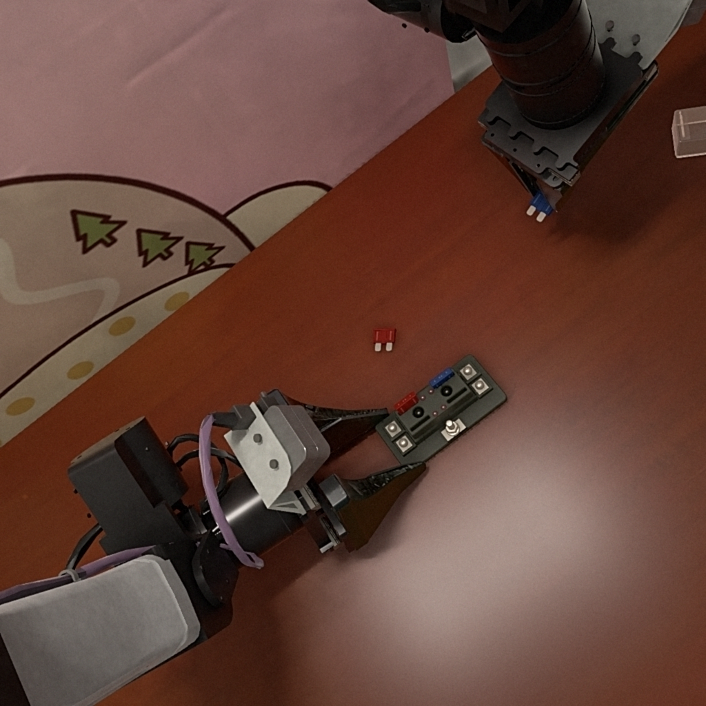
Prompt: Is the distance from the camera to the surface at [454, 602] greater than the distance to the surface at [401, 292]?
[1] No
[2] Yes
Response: 1

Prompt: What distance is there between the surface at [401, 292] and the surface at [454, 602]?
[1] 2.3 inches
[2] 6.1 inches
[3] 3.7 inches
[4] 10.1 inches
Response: 4

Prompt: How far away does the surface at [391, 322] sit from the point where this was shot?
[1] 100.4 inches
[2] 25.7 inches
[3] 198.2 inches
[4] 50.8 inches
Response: 2

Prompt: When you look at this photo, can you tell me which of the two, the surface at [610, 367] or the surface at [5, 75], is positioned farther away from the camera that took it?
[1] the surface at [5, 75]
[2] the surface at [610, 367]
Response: 2

